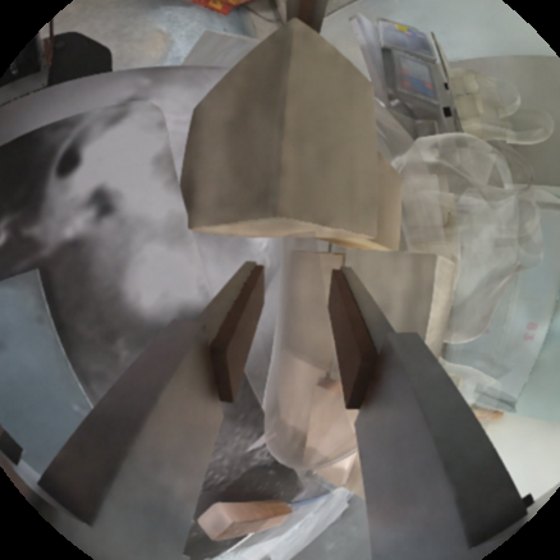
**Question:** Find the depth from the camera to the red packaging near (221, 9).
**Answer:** 25.9 inches.

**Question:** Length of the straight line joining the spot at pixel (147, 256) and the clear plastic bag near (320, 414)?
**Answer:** 3.7 inches.

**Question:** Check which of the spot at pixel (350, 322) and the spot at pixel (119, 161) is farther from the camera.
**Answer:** The spot at pixel (119, 161).

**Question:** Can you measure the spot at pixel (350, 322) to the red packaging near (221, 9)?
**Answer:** 64.3 inches.

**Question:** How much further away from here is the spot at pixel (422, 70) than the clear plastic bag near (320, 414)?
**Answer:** 8.0 inches.

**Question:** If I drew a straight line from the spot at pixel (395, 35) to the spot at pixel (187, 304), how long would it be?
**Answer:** 25.9 inches.

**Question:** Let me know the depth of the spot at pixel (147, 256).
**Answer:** 3.4 inches.

